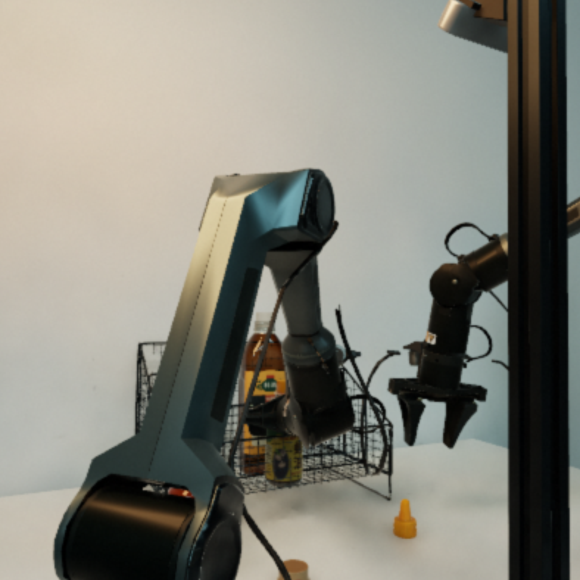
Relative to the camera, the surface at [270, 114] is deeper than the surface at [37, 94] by 18.6 cm.
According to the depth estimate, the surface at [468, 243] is 131.5 cm from the camera.
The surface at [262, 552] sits 67.8 cm from the camera.
